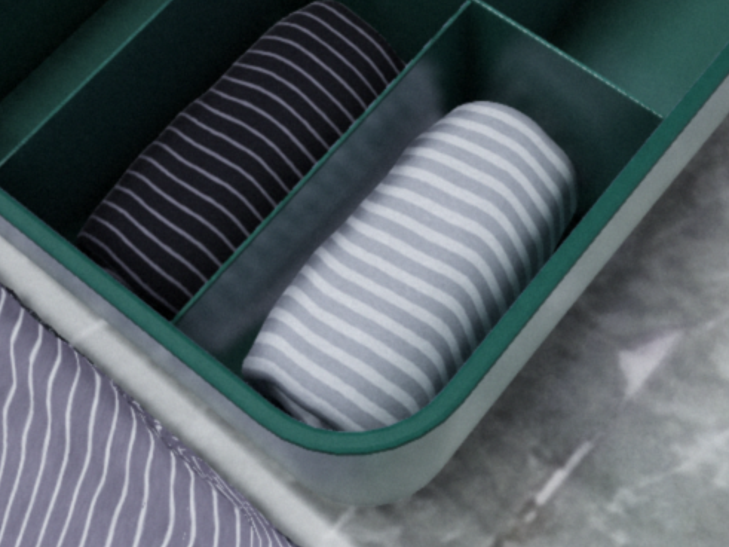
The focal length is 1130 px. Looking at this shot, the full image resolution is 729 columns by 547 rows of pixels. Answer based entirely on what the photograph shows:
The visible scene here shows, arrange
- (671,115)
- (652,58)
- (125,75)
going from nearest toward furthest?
(671,115), (125,75), (652,58)

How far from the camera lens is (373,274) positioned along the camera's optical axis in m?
0.274

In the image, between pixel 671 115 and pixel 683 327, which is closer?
pixel 671 115

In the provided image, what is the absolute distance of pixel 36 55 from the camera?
348 mm

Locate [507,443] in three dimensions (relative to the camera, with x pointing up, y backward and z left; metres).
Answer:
(-0.046, -0.307, -0.039)

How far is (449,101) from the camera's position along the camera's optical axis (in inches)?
12.34

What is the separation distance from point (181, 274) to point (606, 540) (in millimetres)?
131

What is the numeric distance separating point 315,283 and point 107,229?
0.189ft

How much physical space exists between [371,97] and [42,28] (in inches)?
4.44

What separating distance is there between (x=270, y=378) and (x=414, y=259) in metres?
0.046

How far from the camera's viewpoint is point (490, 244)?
28.1 cm

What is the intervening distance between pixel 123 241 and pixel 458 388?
0.106 m

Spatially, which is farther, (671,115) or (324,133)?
(324,133)

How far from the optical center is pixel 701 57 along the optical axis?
13.87 inches

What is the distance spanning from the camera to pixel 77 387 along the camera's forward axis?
30.6 cm

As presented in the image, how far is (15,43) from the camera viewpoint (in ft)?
1.105

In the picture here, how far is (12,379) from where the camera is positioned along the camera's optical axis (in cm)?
30.8

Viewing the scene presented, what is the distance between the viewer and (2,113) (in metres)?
0.346

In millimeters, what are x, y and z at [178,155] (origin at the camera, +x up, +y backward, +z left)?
(31, -292, 48)

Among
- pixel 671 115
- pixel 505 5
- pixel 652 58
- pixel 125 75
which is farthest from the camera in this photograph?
pixel 652 58

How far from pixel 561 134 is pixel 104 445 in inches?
5.81

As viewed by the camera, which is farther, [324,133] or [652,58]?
[652,58]

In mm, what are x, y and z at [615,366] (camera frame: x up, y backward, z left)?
(-26, -316, -70)
